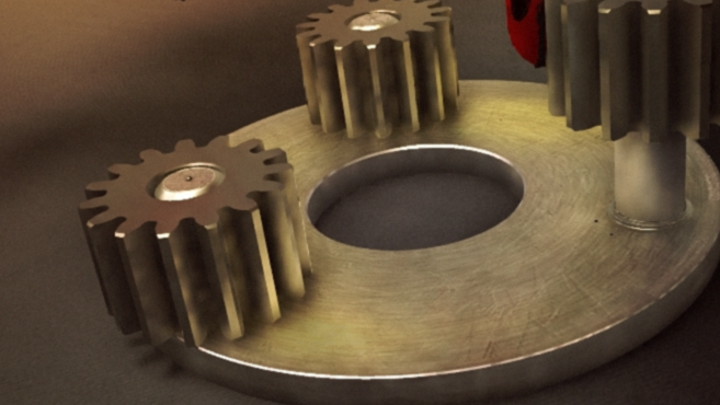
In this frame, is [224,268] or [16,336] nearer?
[224,268]

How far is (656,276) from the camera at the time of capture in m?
0.198

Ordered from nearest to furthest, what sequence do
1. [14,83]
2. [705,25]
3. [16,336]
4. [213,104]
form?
[705,25] → [16,336] → [213,104] → [14,83]

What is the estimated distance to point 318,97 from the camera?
0.896ft

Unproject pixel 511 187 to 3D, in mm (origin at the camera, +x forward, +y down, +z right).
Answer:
(251, -4, 37)

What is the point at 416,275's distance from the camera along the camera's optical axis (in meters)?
0.210

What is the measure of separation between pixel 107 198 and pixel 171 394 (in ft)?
0.130

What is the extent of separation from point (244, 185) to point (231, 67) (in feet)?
0.546

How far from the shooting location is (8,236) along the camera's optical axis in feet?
0.874

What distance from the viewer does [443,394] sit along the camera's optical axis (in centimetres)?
18.3

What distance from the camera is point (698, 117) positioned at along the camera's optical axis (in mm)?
185

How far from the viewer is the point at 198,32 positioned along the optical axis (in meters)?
0.398

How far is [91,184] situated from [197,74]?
153 millimetres

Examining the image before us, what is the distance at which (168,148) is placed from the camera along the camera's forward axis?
0.303m

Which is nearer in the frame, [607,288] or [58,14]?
[607,288]

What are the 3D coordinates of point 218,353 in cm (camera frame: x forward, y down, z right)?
(19.5, 2.8, -2.7)

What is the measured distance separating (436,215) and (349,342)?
63 millimetres

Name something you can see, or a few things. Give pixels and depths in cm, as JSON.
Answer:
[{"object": "metal planetary gear", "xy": [181, 256], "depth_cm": 18.9}]
